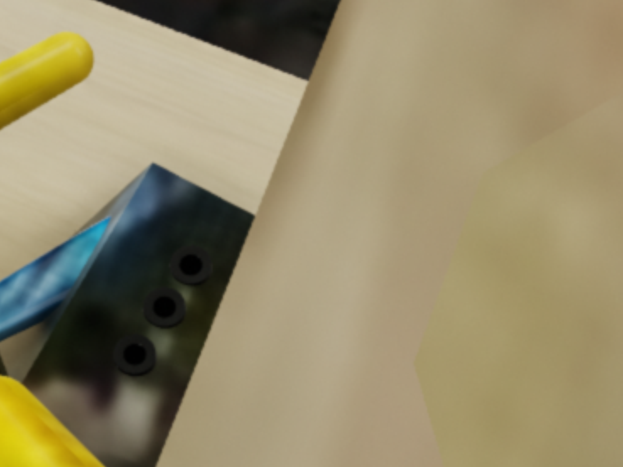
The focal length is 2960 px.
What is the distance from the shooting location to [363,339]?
0.45 meters

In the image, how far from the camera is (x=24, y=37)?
2.761 ft

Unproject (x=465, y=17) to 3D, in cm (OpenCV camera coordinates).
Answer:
(2.4, -3.4, 47.2)

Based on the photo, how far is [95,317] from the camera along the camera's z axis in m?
0.76

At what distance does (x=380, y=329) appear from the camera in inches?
17.70

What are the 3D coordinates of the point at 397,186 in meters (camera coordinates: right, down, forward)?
(0.013, -0.007, 0.459)

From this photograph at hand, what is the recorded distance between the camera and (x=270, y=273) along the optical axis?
0.45 metres

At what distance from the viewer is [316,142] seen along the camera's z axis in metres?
0.46

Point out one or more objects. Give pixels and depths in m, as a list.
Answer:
- leaning hex key [27,445]: 0.562 m

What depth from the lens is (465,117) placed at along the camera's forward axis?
1.527 ft

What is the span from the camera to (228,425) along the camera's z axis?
44.0 cm
